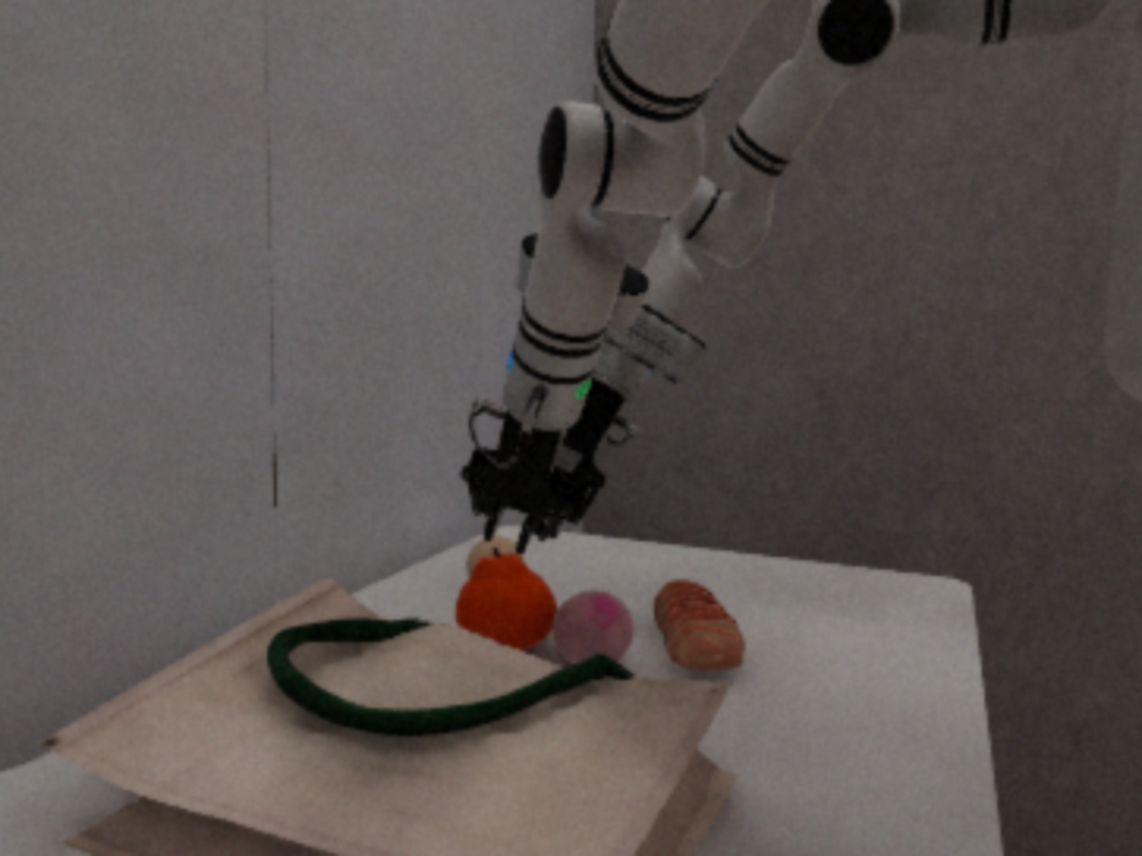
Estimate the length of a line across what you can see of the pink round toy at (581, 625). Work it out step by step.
Actual size ~ 6.4 cm
Opposite edges: (554, 628), (631, 622)
Size in pixels = sqrt((631 - 554)**2 + (628 - 622)**2) = 77 px
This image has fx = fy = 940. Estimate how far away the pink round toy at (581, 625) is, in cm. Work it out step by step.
Distance = focal length * actual size / size in pixels = 940 * 6.4 / 77 = 78.1 cm
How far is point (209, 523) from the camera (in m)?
0.772
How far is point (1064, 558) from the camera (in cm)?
142.9
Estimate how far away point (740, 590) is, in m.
1.017
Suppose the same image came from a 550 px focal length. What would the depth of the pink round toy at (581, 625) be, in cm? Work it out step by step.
Distance = focal length * actual size / size in pixels = 550 * 6.4 / 77 = 45.7 cm
